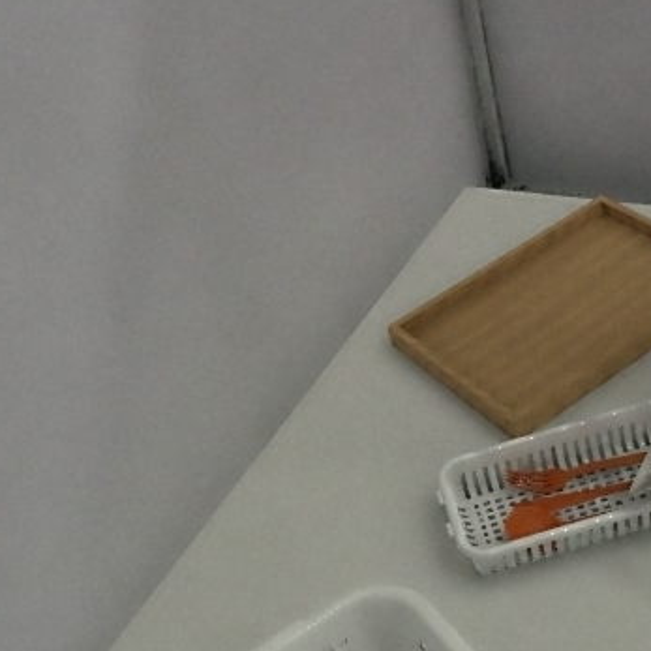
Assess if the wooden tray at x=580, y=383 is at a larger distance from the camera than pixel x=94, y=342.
Yes
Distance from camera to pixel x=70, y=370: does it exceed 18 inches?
Yes
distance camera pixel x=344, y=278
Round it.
41 inches
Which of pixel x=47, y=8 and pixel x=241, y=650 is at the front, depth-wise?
Pixel x=47, y=8
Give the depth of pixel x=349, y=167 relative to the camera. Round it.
40 inches
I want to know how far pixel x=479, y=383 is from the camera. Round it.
38 inches
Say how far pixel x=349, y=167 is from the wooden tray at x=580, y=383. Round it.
12 inches
